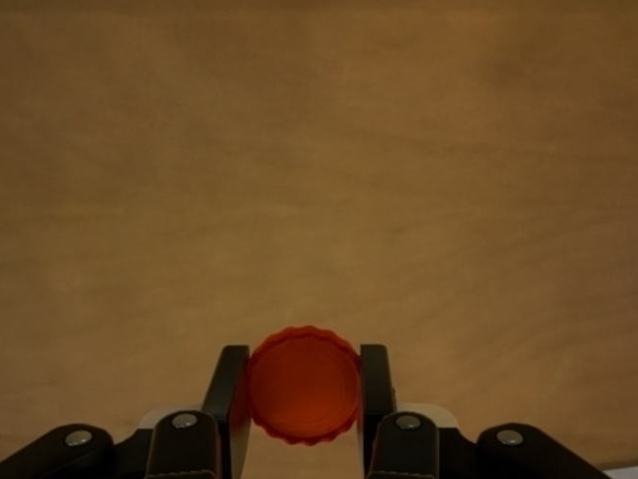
Between the red disc at (285, 385) and the spot at (230, 66), the greater distance from the camera belongs to the spot at (230, 66).
In this image, the depth of the spot at (519, 336) is roughly 271 millimetres.
The depth of the spot at (475, 428) is 282 millimetres.
From where the picture was taken, the spot at (618, 264) is about 263 millimetres away.
Measured in 3D, the distance from the spot at (475, 428) to the red disc at (285, 385) is 141 millimetres.
The Euclidean distance from the spot at (618, 264) to the spot at (483, 273) measures 53 millimetres.
The z-distance from the camera to the spot at (123, 293) is 269 millimetres.
The z-distance from the camera to the spot at (483, 273) is 265 millimetres.
